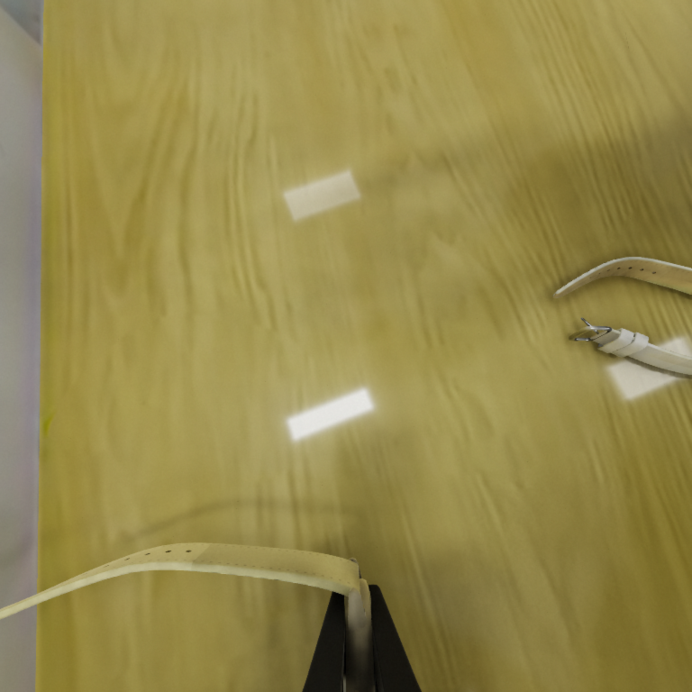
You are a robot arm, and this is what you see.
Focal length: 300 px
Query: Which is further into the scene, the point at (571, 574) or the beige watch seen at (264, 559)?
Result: Between the beige watch seen at (264, 559) and the point at (571, 574), the one that lies farther from the camera is the point at (571, 574).
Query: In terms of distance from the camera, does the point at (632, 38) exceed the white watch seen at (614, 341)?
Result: Yes
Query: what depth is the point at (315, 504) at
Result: The distance between the camera and the point at (315, 504) comes out to 14.7 cm.
